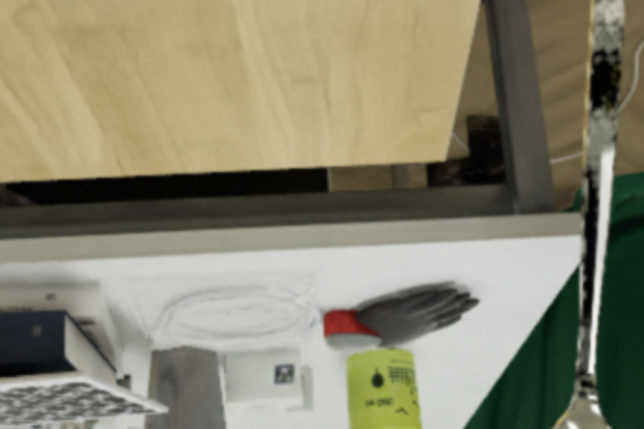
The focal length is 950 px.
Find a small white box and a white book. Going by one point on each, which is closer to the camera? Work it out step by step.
Small white box: at (245, 372), depth ≈ 104.7 cm
White book: at (60, 296), depth ≈ 79.0 cm
Comparison: 79.0 < 104.7
Closer to the camera: white book
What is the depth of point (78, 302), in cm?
79.1
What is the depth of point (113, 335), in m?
0.907
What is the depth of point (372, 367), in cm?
108.5
